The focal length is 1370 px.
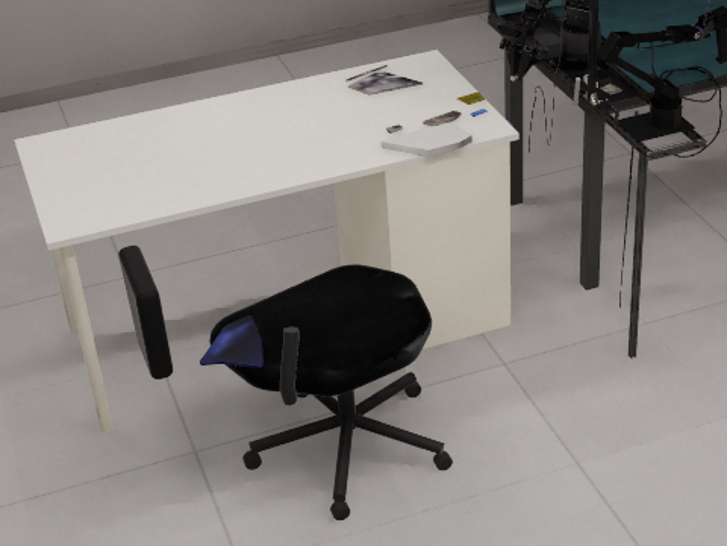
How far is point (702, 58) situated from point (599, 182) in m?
0.51

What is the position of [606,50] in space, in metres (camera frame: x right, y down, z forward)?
(0.669, -0.611, 3.752)

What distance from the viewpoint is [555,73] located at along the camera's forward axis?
4.28m

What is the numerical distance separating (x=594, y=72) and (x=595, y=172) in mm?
403

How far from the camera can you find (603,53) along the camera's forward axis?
3.76 metres

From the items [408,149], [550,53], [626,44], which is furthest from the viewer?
[550,53]

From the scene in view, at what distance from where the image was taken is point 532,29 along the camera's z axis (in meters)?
4.07

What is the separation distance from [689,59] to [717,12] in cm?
51.9

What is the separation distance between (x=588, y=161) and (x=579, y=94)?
0.25m

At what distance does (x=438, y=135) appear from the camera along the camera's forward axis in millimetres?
4027

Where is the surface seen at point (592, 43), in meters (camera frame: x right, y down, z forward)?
(0.672, -0.672, 3.990)

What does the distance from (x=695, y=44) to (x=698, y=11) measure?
266mm

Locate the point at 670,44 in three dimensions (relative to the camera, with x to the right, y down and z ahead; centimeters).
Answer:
(99.9, -74.3, 443.2)

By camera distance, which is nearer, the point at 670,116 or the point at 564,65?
the point at 670,116

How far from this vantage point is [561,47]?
165.00 inches

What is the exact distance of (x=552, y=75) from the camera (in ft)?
14.16

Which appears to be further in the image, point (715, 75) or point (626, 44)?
point (715, 75)

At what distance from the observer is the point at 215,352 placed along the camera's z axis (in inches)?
143.87

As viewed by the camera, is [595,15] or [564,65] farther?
[564,65]

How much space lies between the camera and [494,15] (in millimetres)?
4658

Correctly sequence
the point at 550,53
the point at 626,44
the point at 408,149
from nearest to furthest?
1. the point at 626,44
2. the point at 408,149
3. the point at 550,53

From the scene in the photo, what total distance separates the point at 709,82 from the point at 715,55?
17.3 centimetres

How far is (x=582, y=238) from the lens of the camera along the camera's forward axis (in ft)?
14.81
